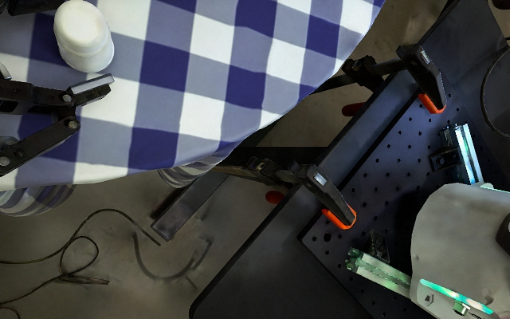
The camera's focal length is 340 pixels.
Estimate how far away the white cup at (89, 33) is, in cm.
24.6
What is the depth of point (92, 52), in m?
0.257
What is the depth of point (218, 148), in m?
0.356
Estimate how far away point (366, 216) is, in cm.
41.1
